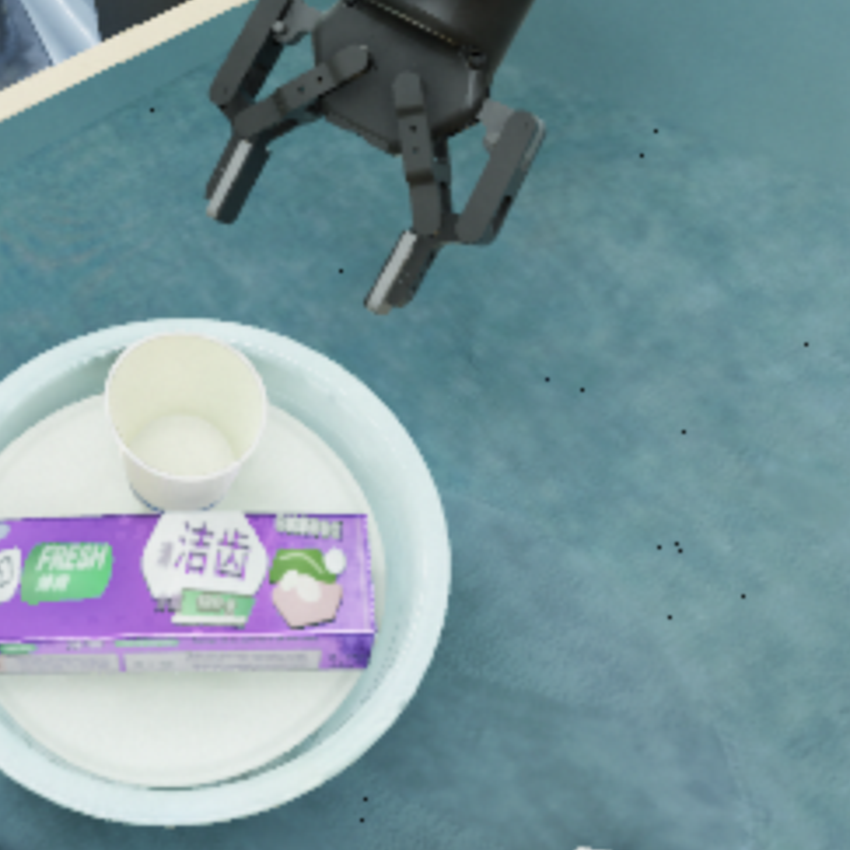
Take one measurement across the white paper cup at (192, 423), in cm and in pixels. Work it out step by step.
Real span ~ 7.6 cm
Endpoints: (108, 423), (265, 423)
Span in the image = 265 - 108 = 157 px
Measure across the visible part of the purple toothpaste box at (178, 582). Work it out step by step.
Real span ~ 7.1 cm
Endpoints: (178, 514), (180, 670)
Span in the image = sqrt((180 - 178)**2 + (670 - 514)**2) = 156 px
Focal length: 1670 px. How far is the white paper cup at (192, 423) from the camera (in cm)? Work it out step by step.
Distance from the camera = focal length * real span / span in the image = 1670 * 7.6 / 157 = 80.8 cm
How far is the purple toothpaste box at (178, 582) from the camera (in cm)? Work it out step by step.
Distance from the camera = focal length * real span / span in the image = 1670 * 7.1 / 156 = 76.0 cm
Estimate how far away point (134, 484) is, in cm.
79.8
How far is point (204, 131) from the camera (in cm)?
102.2
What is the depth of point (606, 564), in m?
0.87
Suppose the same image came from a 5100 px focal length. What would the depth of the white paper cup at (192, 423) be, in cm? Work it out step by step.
Distance from the camera = focal length * real span / span in the image = 5100 * 7.6 / 157 = 246.9 cm
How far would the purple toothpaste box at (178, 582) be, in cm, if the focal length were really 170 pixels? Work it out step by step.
Distance from the camera = focal length * real span / span in the image = 170 * 7.1 / 156 = 7.7 cm
